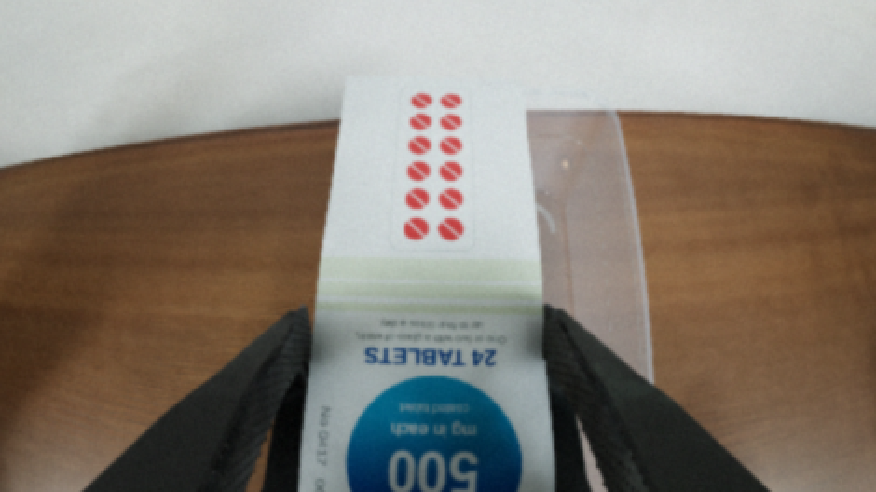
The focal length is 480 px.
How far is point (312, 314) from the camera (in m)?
0.29
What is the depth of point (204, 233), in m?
0.32
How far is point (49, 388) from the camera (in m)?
0.28
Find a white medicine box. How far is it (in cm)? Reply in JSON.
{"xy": [435, 377], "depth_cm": 8.9}
